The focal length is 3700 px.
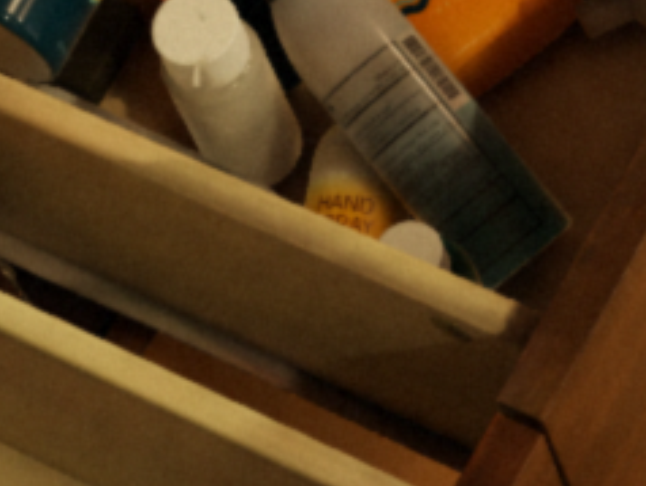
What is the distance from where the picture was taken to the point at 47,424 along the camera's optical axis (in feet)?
3.989

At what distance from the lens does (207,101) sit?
1.238 meters

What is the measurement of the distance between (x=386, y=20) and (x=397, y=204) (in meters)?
0.064

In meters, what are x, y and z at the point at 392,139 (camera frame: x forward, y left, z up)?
(1.238, -0.023, 0.034)

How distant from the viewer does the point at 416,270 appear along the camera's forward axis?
1.109m

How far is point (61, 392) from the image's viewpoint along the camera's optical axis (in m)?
1.161

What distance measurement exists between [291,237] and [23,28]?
194mm

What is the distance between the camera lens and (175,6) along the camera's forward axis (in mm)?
1228

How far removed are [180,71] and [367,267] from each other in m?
0.143

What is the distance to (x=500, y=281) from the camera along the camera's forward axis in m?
1.238

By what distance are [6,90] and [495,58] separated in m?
0.200

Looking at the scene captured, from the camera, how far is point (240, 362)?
49.66 inches

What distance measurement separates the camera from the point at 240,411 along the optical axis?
1.103 m

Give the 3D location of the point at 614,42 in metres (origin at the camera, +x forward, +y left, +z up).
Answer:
(1.299, -0.102, 0.070)

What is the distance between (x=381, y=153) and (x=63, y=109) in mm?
134

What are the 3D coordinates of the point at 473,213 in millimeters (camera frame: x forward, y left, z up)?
(1234, -50, 10)

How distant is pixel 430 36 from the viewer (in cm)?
127.2
